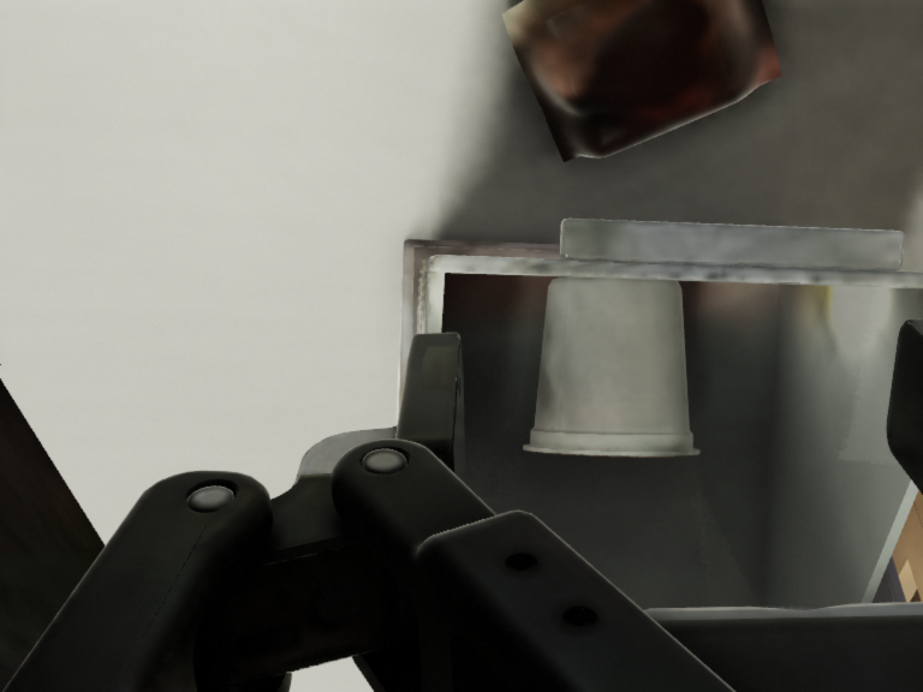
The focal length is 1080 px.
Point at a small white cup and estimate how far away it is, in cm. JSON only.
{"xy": [626, 385], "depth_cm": 26.9}
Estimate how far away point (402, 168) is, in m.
0.287
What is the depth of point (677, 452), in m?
0.270
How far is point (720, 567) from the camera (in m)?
0.313
